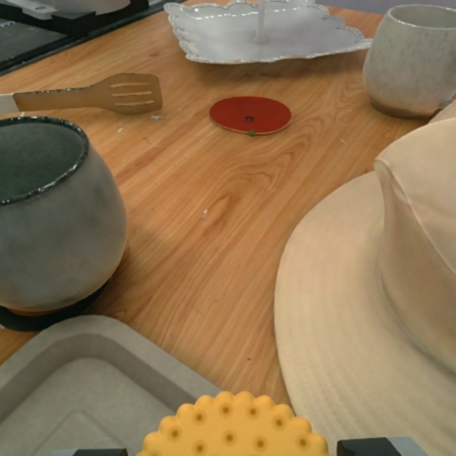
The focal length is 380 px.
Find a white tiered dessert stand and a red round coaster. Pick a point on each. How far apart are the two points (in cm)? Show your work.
White tiered dessert stand: pixel (308, 21), depth ≈ 58.8 cm
Red round coaster: pixel (256, 117), depth ≈ 39.8 cm
Offset across the image ≈ 22.2 cm
Depth offset = 58.8 − 39.8 = 19.0 cm
Straight-line distance = √(offset across the image² + depth offset²) = √(22.2² + 19.0²) = 29.2 cm
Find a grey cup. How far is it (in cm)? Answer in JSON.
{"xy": [29, 229], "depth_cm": 17.6}
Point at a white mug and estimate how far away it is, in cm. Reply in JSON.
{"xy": [440, 49], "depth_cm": 34.4}
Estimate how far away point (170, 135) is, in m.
0.38
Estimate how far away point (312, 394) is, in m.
0.19
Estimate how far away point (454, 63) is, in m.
0.35
